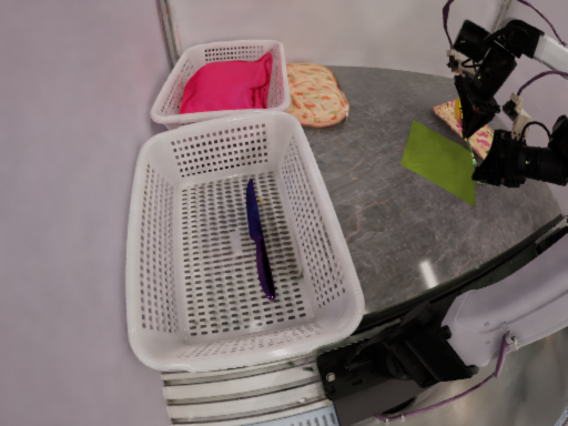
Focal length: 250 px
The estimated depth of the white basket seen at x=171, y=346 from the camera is 26.7 centimeters.
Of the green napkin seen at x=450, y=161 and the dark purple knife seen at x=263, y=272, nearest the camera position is the dark purple knife.
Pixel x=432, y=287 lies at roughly 36.3 centimeters from the camera.
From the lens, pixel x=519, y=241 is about 41.8 centimeters away.
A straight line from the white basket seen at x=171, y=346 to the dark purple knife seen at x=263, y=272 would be 16.8 centimeters long.
